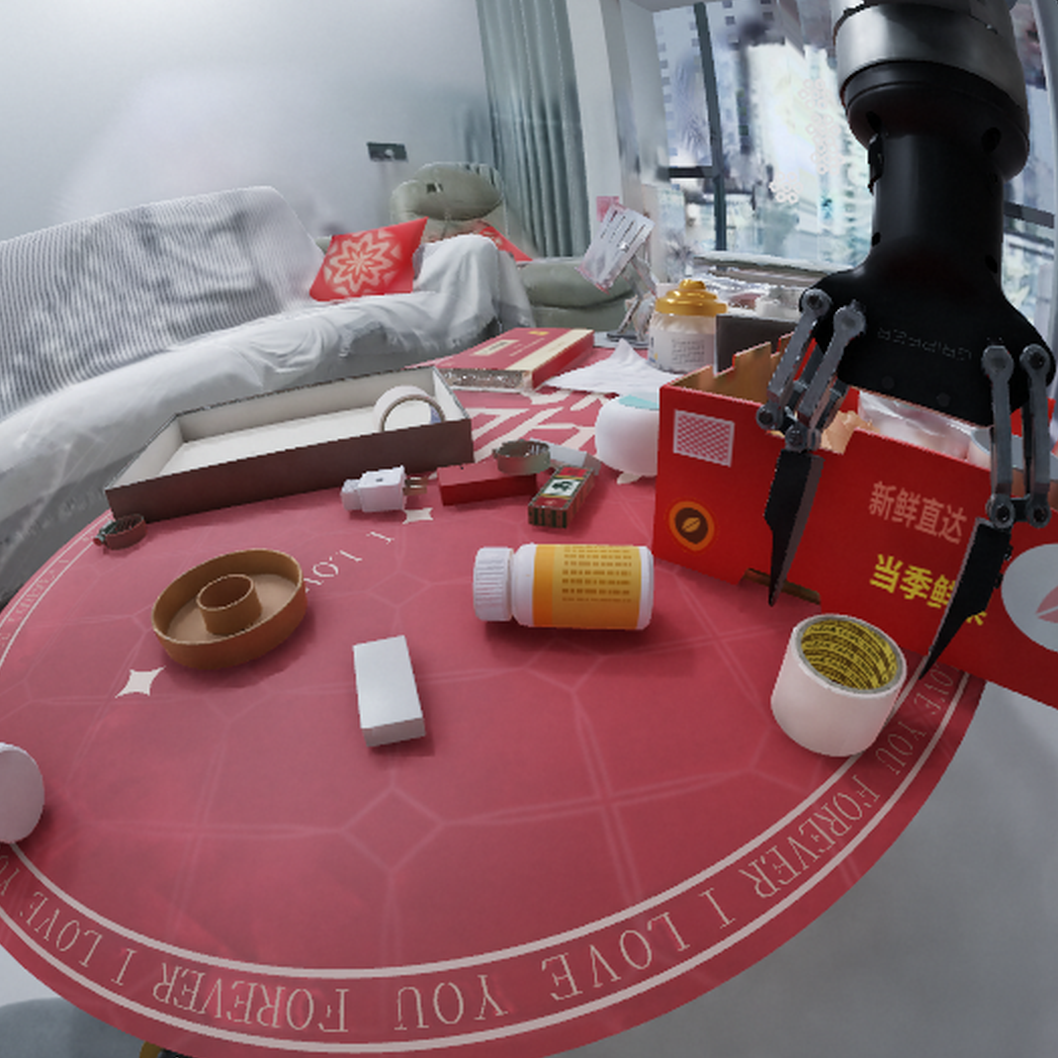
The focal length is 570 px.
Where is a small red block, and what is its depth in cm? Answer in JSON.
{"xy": [480, 488], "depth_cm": 36.5}
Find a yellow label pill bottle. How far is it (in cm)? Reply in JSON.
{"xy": [565, 575], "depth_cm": 22.9}
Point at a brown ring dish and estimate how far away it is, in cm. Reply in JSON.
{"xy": [227, 624], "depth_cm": 26.5}
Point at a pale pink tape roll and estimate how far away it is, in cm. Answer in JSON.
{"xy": [862, 717], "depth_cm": 15.3}
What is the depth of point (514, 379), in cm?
59.7
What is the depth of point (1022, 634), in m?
0.153
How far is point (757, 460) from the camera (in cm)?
22.5
